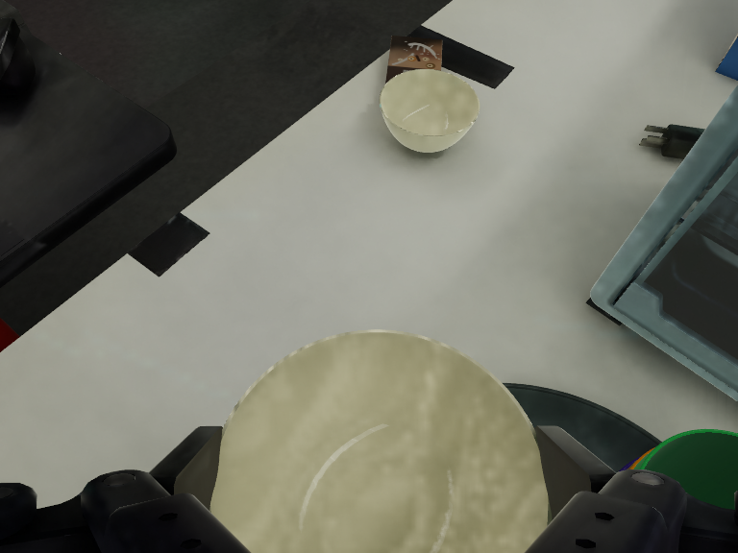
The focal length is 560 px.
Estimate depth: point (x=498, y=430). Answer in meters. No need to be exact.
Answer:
approximately 0.15 meters
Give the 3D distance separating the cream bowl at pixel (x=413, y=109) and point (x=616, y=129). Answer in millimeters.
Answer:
approximately 182 millimeters
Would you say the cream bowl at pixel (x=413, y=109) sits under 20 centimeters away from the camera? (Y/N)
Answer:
N
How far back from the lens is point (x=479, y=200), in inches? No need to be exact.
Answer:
approximately 18 inches
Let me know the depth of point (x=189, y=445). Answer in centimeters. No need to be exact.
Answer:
approximately 12 centimeters
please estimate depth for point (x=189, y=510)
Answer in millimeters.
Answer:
approximately 76 millimeters
